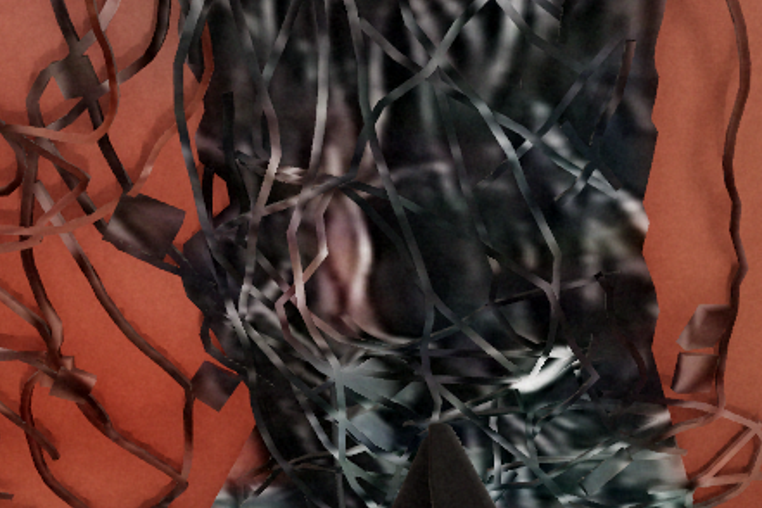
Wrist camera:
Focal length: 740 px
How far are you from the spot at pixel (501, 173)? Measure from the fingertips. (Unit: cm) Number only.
4.6

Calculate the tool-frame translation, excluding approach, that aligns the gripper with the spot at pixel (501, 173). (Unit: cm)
1.0 right, 3.9 up

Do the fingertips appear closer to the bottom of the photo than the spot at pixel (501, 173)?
yes

